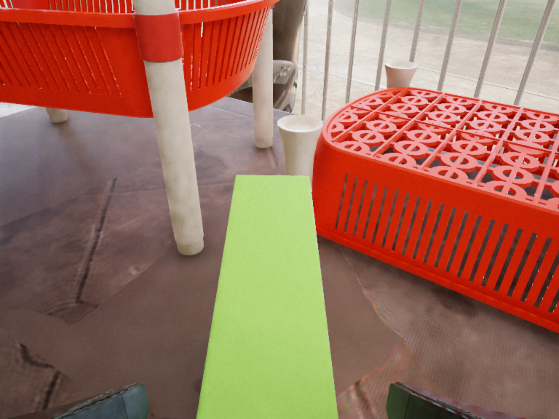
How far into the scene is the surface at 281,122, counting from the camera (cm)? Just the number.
28.9
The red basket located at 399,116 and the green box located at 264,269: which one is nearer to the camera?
green box
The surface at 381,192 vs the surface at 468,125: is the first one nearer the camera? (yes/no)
yes
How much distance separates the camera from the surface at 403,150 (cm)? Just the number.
29.3
